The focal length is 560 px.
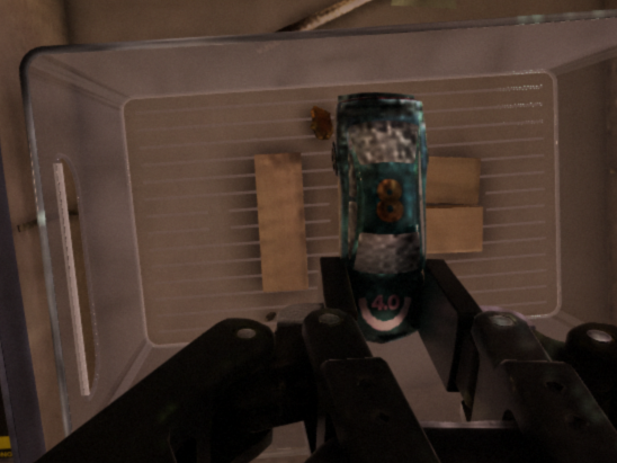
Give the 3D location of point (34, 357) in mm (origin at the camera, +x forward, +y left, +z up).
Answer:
(228, 115, -53)

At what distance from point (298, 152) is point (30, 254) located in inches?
5.55

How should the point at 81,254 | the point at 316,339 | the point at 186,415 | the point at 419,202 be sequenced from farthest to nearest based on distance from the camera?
the point at 81,254 → the point at 419,202 → the point at 316,339 → the point at 186,415

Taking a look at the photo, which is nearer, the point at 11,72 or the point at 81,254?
the point at 11,72

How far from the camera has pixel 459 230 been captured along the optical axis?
0.312 m

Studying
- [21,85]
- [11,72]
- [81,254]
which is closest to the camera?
[21,85]

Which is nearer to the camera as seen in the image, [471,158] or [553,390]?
[553,390]

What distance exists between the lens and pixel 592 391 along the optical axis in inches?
4.63

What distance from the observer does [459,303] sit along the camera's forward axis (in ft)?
0.450

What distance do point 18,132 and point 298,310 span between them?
166mm

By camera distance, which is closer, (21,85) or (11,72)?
(21,85)

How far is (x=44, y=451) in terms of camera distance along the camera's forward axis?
0.229m

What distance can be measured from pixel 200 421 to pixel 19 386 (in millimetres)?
151

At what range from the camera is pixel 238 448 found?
0.374ft

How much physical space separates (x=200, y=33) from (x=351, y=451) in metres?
0.273

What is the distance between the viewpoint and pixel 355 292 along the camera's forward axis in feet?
0.522

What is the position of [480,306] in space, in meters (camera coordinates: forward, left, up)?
(0.142, -0.043, -0.019)

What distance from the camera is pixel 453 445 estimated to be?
89 millimetres

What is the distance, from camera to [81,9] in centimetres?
29.7

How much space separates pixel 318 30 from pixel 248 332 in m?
0.116

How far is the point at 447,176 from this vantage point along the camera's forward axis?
0.308 meters

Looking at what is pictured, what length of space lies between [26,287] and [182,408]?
0.547 feet

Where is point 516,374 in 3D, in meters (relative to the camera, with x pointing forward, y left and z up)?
(0.097, -0.035, -0.024)
